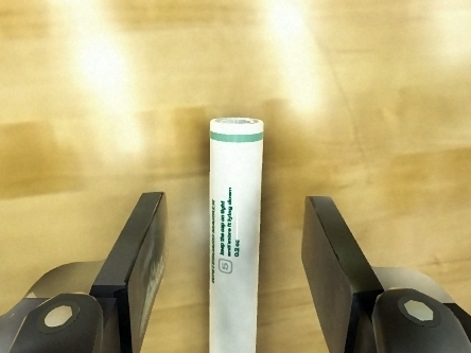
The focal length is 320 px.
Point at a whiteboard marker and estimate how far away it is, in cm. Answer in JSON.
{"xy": [227, 317], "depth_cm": 10.9}
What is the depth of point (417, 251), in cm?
13.4
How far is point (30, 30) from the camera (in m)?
0.101
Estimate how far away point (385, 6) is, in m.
0.112
